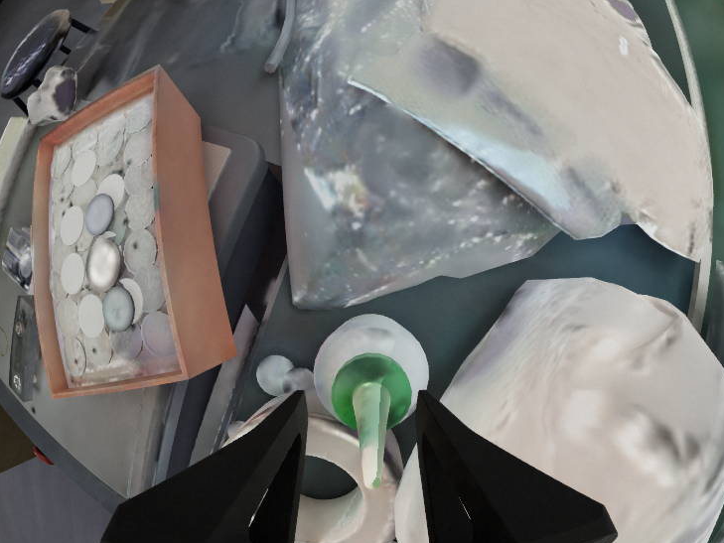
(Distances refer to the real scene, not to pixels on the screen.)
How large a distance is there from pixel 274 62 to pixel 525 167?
200 mm

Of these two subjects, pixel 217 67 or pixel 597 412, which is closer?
pixel 597 412

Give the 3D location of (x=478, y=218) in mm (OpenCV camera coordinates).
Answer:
(85, -39, 235)

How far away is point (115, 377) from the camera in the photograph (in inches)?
6.08

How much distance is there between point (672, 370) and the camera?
0.10 meters

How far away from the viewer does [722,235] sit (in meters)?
0.24

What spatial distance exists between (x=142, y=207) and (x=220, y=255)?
73mm

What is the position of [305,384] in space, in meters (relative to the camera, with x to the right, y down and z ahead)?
(-0.042, 0.084, 0.237)

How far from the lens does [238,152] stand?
227 mm

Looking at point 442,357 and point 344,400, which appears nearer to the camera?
point 344,400

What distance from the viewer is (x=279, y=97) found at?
238 millimetres

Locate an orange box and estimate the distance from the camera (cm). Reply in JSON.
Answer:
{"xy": [193, 274], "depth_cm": 17.4}

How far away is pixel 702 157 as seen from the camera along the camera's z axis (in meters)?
0.20

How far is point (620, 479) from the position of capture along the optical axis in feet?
0.24

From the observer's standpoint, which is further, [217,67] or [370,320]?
[217,67]

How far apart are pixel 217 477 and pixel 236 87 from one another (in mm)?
280

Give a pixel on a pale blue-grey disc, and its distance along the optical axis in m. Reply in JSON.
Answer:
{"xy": [116, 314], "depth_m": 0.152}

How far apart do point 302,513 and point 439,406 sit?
0.20 metres

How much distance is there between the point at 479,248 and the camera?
0.24m
